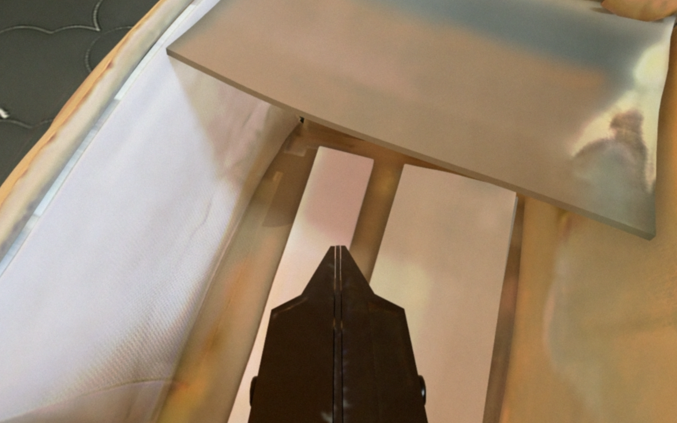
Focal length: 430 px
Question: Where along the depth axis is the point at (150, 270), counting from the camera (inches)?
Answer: Approximately 10.8 inches.

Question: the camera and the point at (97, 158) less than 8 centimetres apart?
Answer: Nope

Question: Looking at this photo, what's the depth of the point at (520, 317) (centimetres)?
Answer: About 33.0 centimetres.

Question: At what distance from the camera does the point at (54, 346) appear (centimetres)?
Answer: Around 20.2 centimetres.

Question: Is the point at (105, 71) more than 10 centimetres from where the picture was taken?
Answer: Yep

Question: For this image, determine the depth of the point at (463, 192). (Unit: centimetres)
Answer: It's roughly 35.9 centimetres from the lens.

